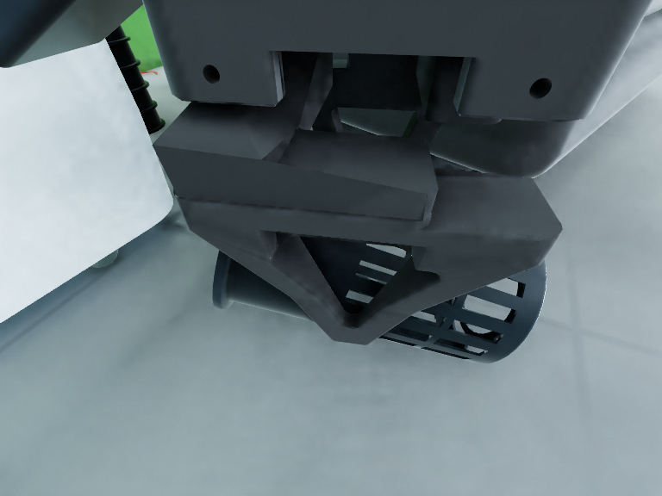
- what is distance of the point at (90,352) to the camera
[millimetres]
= 183
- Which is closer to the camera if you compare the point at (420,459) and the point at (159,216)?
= point at (420,459)
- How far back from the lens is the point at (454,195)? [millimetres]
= 57
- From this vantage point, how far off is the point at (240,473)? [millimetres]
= 135
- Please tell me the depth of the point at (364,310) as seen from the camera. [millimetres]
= 103
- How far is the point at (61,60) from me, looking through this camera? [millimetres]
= 152
